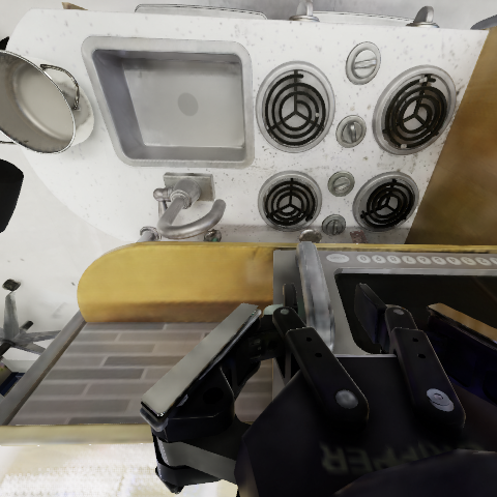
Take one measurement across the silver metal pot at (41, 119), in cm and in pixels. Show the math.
Actual size ≈ 13.4 cm
Edge pixels: (28, 149), (50, 62)
Size in pixels = √((50 - 28)² + (149 - 62)²) = 90 px
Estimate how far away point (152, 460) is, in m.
0.138
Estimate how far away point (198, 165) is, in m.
0.451
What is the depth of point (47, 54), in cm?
35.6
